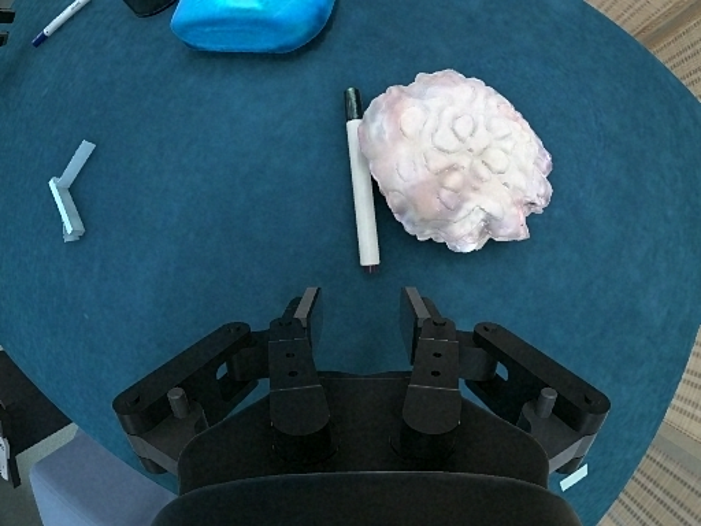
### is point 496,44 closer than 38 centimetres to the camera
yes

### distance from camera to the white marker seen at 364,177?
roughly 22.5 centimetres

### What's the range from the camera to point 411,239?
roughly 23.9 centimetres

### Could you estimate how far point 33,355 is from the camera?
roughly 25.9 centimetres

### Depth to point 200,39, please.
roughly 20.8 centimetres

### Distance of point 635,278 from the lens?
roughly 23.2 centimetres

### What's the depth to point 618,339?
roughly 23.4 centimetres

### does point 386,334 sit further than 10 centimetres away from the lens
yes

